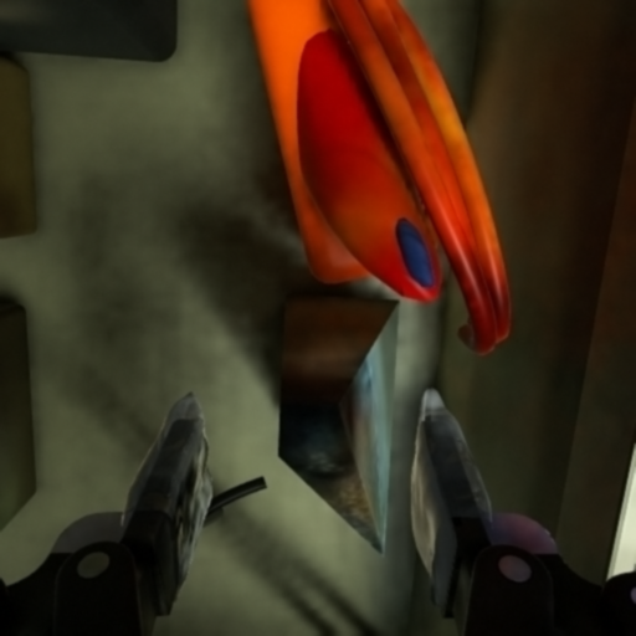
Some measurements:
My fingers reach the spot at pixel (16, 497) once I move one hundred sixty-two millimetres left, one hundred twenty-five millimetres down and one hundred millimetres forward.
From the fingertips, the distance to the teal brown container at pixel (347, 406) comes to thirteen millimetres.
Aiming the tool tip at the spot at pixel (630, 230) without moving forward requires eighty-three millimetres right and forty-eight millimetres up.
